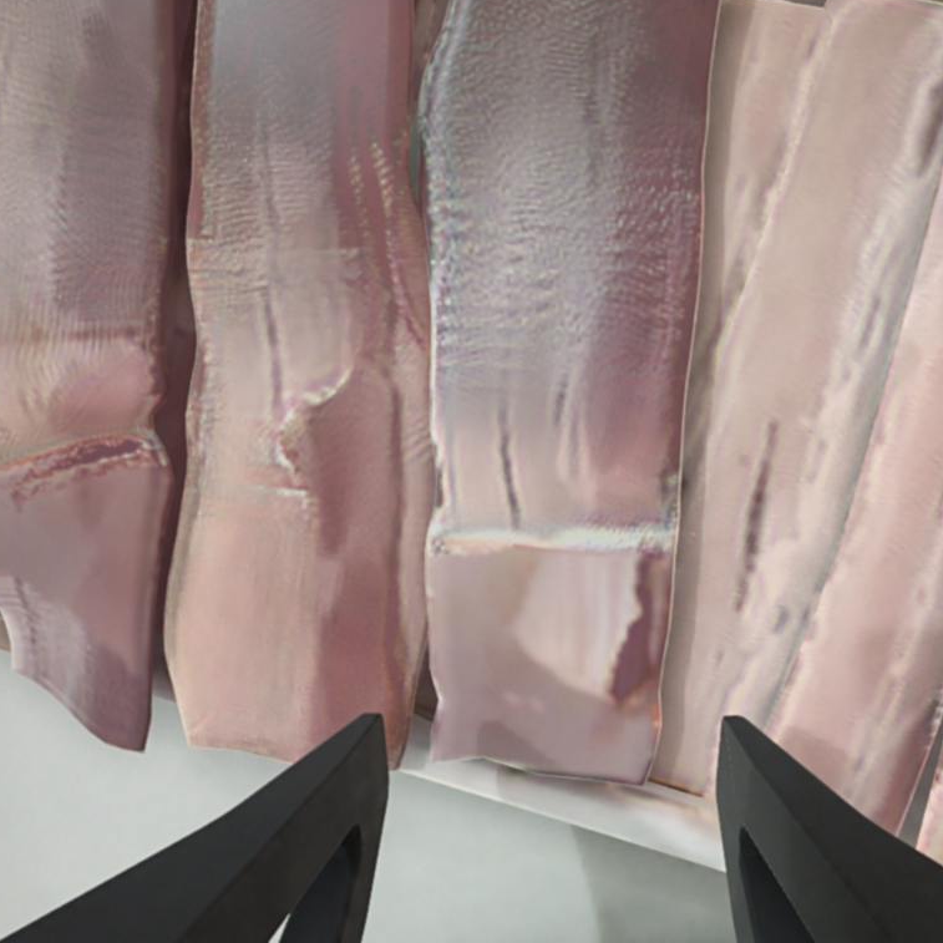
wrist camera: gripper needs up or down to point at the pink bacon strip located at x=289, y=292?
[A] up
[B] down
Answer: A
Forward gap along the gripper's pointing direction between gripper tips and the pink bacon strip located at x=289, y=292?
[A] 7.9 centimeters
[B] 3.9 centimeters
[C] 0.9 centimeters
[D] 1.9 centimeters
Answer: B
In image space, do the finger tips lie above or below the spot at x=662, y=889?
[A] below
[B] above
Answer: B
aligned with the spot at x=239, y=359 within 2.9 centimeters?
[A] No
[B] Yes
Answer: A
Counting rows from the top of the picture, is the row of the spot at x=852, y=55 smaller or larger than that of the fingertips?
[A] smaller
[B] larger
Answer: A
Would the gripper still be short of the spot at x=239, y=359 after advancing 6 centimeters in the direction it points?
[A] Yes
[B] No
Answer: B
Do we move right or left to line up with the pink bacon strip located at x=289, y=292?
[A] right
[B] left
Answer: B
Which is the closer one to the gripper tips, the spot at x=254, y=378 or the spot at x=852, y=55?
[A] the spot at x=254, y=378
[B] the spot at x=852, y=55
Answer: A
